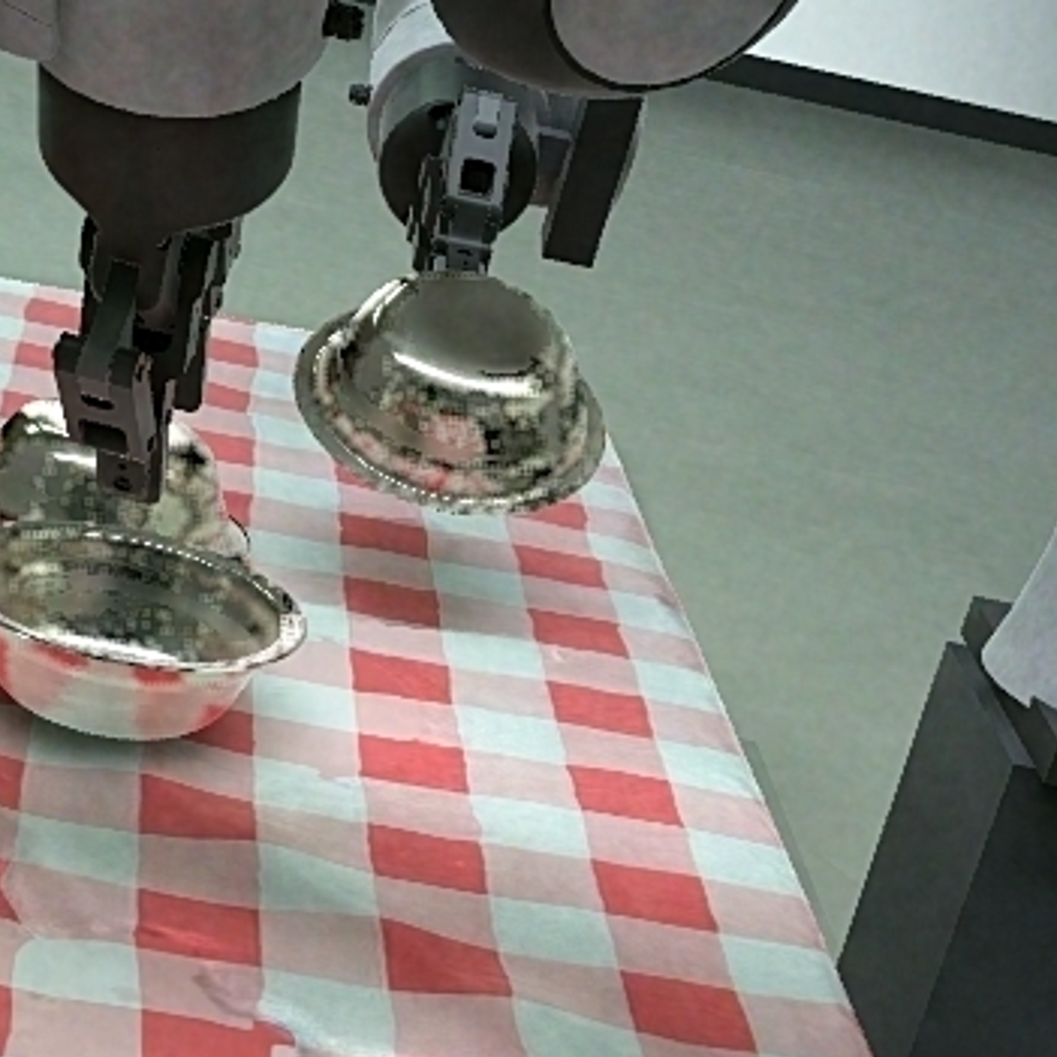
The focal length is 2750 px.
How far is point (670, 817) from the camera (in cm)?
102.2
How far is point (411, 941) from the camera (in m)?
0.885
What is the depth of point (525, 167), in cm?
127.4
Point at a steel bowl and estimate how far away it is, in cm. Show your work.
Pixel: (444, 386)
Edges: (337, 461), (571, 344)
Size in pixels = √((571 − 337)² + (461 − 344)²) = 262 px
Actual size ≈ 10.8 cm
Depth = focal length × actual size ÷ size in pixels = 2750 × 10.8 ÷ 262 = 113.4 cm
